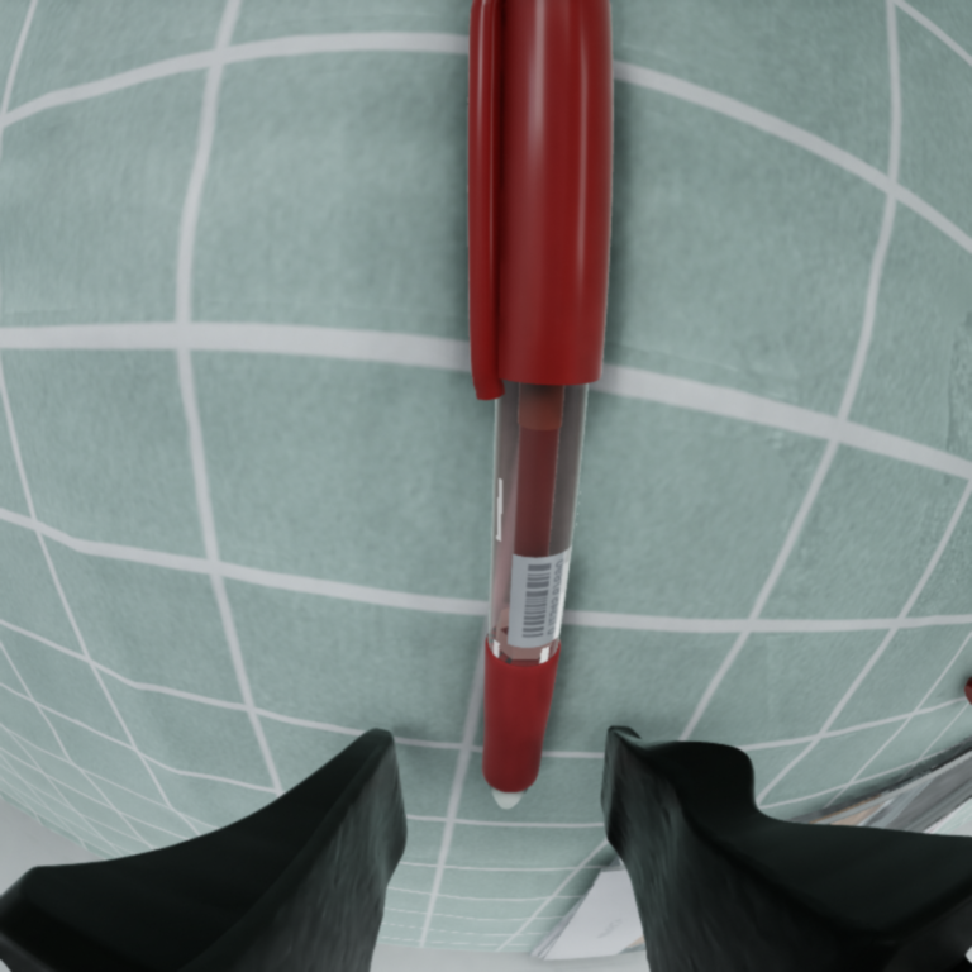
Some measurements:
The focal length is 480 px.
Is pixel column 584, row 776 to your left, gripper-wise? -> no
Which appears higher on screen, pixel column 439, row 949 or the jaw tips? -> the jaw tips
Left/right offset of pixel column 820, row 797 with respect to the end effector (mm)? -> 115 to the right
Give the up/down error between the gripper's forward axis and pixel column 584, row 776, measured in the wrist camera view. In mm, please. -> 13 down
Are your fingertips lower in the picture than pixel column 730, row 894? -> no
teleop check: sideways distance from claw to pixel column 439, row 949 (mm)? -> 33 to the left
